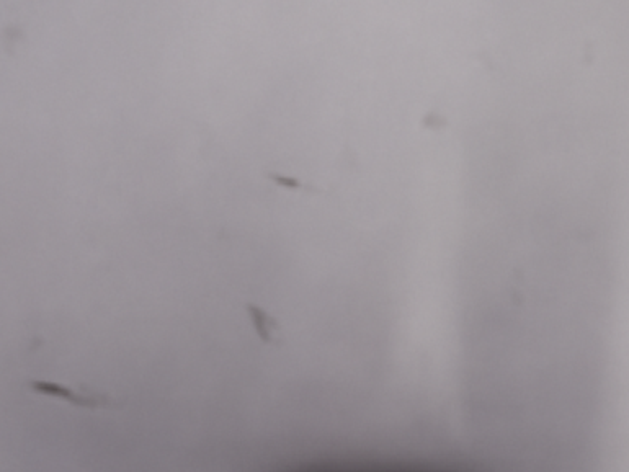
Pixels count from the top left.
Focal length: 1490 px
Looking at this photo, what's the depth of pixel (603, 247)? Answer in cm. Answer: 21 cm
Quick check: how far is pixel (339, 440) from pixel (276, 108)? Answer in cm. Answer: 5 cm
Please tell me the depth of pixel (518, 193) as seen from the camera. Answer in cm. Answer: 21 cm
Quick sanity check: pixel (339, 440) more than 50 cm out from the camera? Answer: nope
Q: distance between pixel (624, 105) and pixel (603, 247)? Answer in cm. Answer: 2 cm
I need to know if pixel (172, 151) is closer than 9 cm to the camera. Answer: nope
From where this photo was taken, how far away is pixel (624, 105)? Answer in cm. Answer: 21 cm
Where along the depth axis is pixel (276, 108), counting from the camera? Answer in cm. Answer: 21 cm
